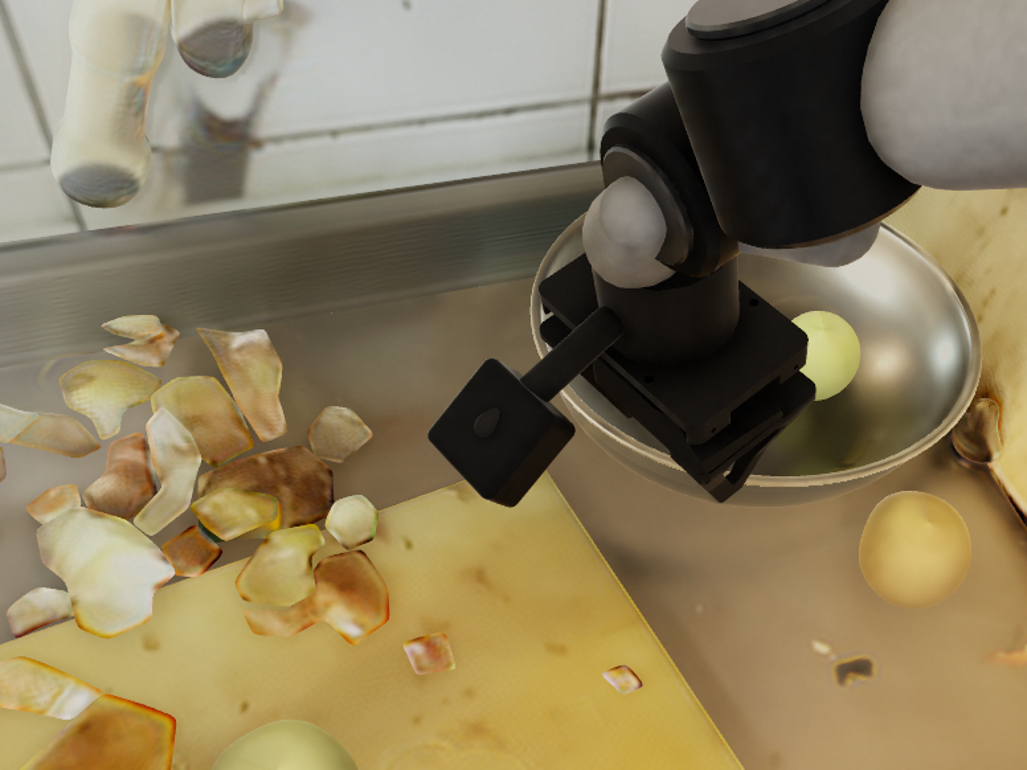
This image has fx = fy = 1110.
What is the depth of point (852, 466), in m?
0.674
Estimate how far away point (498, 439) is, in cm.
41.7
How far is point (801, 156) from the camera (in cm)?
28.3
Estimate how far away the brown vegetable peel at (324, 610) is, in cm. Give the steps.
True size ~ 5.6 cm
Edge pixels: (287, 636), (379, 574)
Size in the image = sqrt((379 - 287)**2 + (636 - 574)**2) = 111 px
Distance = focal length * true size / size in the image = 1110 * 5.6 / 111 = 56.0 cm
